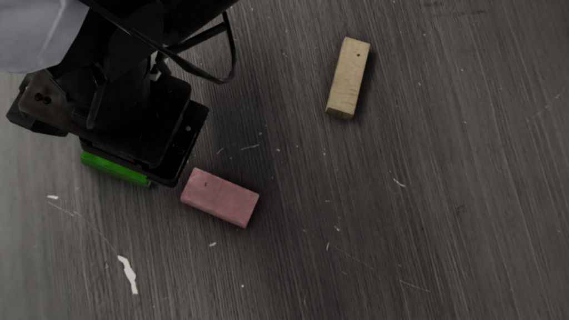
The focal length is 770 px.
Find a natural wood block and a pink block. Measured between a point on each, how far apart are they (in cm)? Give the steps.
Natural wood block: pixel (355, 69), depth ≈ 70.1 cm
Pink block: pixel (227, 204), depth ≈ 64.0 cm
Offset in the image plane ≈ 16.5 cm
Depth offset = 70.1 - 64.0 = 6.1 cm
Total distance = √(offset in the image plane² + depth offset²) = √(16.5² + 6.1²) = 17.6 cm
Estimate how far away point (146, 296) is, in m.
0.620
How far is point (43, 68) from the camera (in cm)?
35.0
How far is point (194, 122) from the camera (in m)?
0.558
